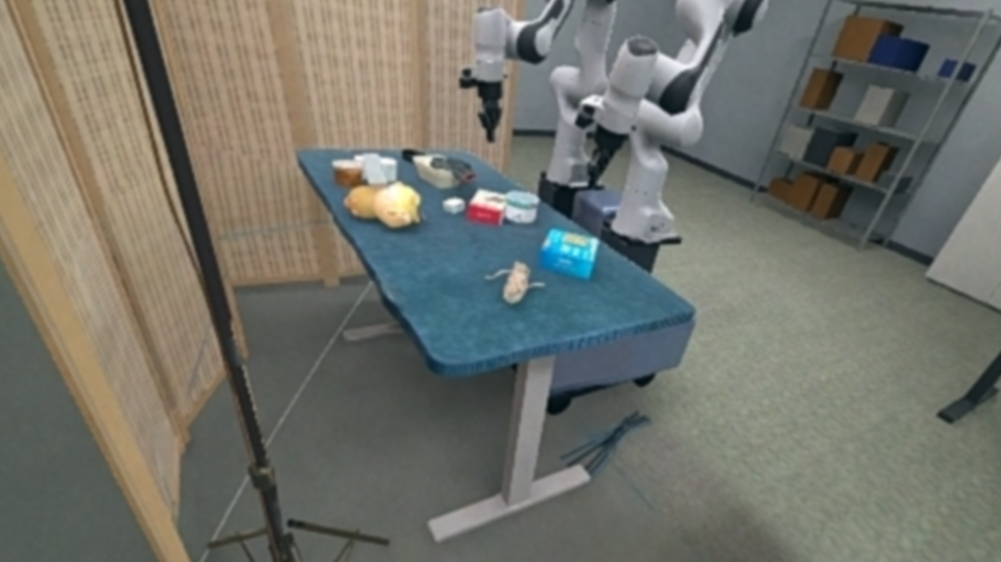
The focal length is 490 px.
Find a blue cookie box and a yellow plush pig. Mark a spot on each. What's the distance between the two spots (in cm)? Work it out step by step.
Blue cookie box: at (563, 251), depth ≈ 127.6 cm
Yellow plush pig: at (396, 199), depth ≈ 130.8 cm
Gap across the image ≈ 46.4 cm
Depth gap = 130.8 − 127.6 = 3.2 cm
Total distance = √(gap across the image² + depth gap²) = √(46.4² + 3.2²) = 46.5 cm
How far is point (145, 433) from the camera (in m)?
1.20
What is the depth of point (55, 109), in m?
1.00
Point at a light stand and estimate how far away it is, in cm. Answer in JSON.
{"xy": [187, 191], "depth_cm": 54.3}
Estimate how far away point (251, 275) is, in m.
2.27
